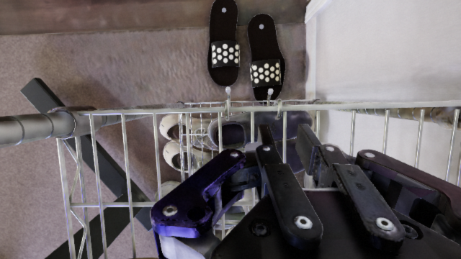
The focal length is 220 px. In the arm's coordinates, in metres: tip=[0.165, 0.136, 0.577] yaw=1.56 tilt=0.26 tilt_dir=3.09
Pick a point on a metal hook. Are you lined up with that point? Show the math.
Metal hook: at (226, 103)
Going straight down, the gripper lands at: (245, 107)
Offset right in the picture ≈ -0.043 m
Offset up in the picture ≈ 0.026 m
Picture right, in the arm's axes = (cos(yaw), sin(yaw)) = (cos(1.56), sin(1.56)) = (0.011, 1.000)
Picture up, in the arm's axes = (-sin(yaw), cos(yaw)) = (-1.000, 0.011)
Move = offset right × picture right + offset up × picture up = -0.043 × (0.011, 1.000) + 0.026 × (-1.000, 0.011) = (-0.026, -0.043) m
New position = tip + move = (0.165, 0.136) + (-0.026, -0.043) = (0.139, 0.093) m
Length of the move = √((-0.026)² + (-0.043)²) = 0.050 m
Lined up (within 0.02 m)? 0.050 ≥ 0.02, so no
